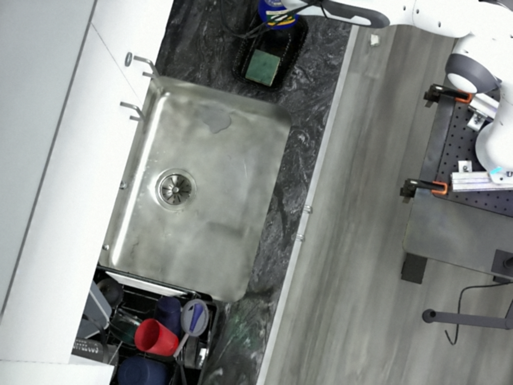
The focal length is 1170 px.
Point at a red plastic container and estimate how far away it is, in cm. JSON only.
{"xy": [163, 338], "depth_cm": 272.6}
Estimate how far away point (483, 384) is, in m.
3.763
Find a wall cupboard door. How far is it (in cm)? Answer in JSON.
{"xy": [68, 192], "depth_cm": 172.2}
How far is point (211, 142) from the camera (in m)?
3.188
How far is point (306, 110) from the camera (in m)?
3.042
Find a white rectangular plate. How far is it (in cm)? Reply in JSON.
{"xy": [126, 280], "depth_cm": 275.5}
